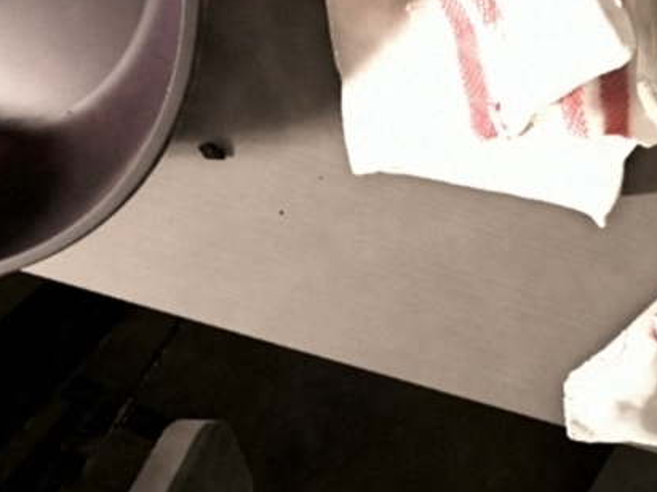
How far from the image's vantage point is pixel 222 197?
1.121ft

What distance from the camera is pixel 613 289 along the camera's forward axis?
306mm

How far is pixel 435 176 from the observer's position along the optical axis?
0.964 feet

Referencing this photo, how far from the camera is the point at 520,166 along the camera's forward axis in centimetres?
27.7

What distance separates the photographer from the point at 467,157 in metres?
0.283

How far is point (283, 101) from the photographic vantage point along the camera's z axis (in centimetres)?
30.3

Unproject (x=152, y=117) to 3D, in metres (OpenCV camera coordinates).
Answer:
(-0.064, -0.056, 0.295)

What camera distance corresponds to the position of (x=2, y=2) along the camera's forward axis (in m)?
0.309

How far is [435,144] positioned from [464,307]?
0.120 metres

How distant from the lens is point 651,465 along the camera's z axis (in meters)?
1.267

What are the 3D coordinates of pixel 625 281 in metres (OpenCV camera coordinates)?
(0.151, 0.021, 0.302)

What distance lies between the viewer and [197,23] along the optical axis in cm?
23.1

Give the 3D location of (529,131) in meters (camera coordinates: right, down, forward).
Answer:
(0.073, -0.040, 0.217)
